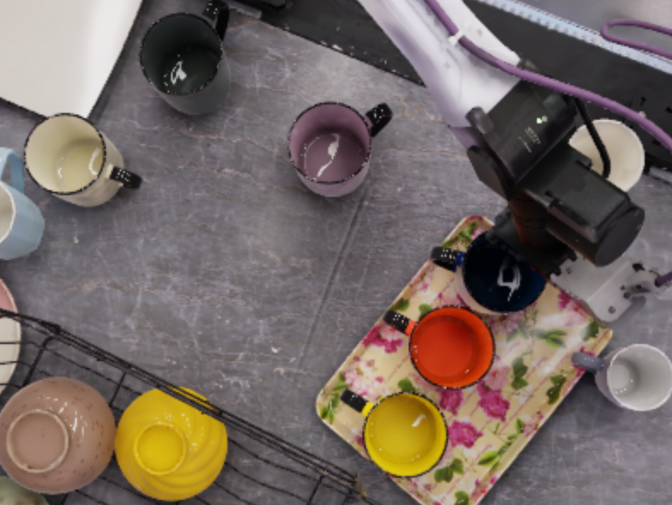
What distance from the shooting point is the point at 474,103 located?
2.045ft

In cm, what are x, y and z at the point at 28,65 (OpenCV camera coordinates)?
(-35.9, -21.7, 99.3)

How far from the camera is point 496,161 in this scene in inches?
25.43

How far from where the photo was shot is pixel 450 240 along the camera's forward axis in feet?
3.127

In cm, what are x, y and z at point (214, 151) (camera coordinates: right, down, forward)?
(-14.3, -11.8, 99.2)

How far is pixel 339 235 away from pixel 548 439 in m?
0.332

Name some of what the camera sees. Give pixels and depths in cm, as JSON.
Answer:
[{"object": "beige mug", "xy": [79, 161], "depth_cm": 98.8}, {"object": "brown pink bowl", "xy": [69, 428], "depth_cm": 86.8}]

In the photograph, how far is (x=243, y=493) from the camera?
936mm

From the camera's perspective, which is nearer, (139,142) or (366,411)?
(366,411)

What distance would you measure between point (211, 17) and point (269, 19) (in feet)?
0.326

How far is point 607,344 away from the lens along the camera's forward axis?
0.944 metres

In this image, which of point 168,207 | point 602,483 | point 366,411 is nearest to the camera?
point 366,411

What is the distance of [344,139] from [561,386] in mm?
375

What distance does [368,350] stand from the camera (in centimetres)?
94.8

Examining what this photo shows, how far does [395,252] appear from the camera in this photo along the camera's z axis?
0.968 m

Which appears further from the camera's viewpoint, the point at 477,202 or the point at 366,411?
the point at 477,202

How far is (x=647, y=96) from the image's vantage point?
95.4 cm

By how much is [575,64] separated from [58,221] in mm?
630
